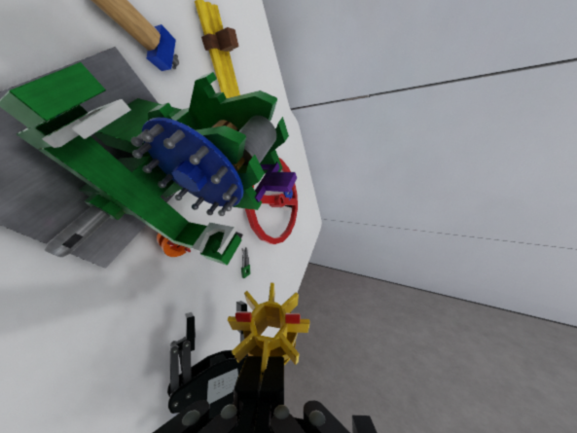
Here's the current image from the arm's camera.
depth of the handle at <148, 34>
I'd estimate 16.2 centimetres.
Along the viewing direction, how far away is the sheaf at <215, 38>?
It's roughly 22.5 centimetres from the lens.
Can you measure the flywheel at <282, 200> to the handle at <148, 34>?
About 27.4 centimetres apart.
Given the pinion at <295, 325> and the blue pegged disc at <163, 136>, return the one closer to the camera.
The pinion is in front.
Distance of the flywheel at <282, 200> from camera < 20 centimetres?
Nope
